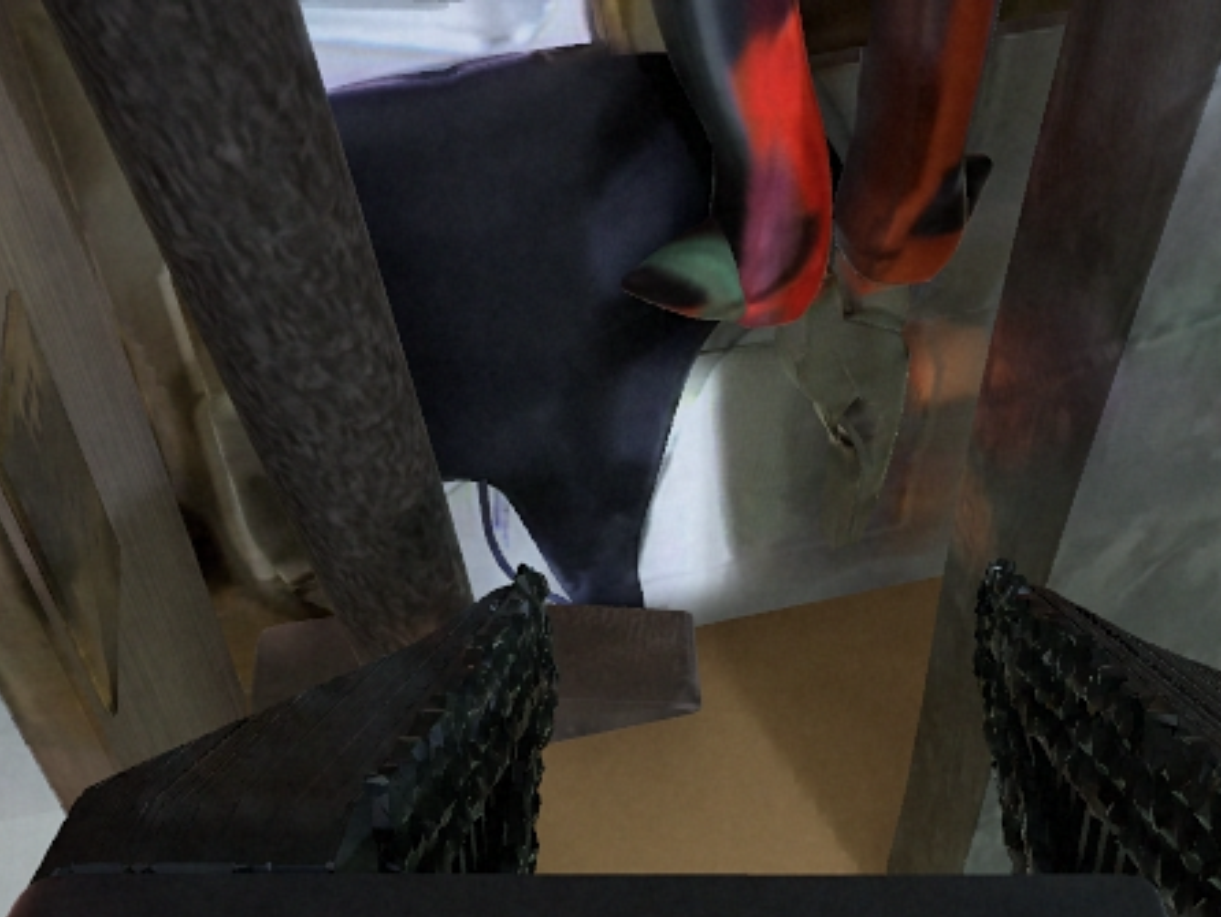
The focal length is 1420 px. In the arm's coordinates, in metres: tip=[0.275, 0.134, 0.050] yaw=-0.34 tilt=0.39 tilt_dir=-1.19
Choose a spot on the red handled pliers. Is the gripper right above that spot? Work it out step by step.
Red handled pliers: at (877, 266)
Where the gripper would land: (586, 146)
Gap right in the image ≈ 0.053 m
Gap up in the image ≈ -0.034 m
Image right, in the arm's axes = (cos(yaw), sin(yaw)) = (cos(-0.34), sin(-0.34)) = (0.943, -0.333)
Image up, in the arm's axes = (-sin(yaw), cos(yaw)) = (0.333, 0.943)
Move = gap right × image right + gap up × image up = 0.053 × (0.943, -0.333) + (-0.034) × (0.333, 0.943) = (0.039, -0.050) m
Goal = tip + move = (0.275, 0.134) + (0.039, -0.050) = (0.314, 0.084) m
Distance to move = √(0.039² + (-0.050)²) = 0.063 m
Lined up (within 0.02 m)? 0.063 ≥ 0.02, so no
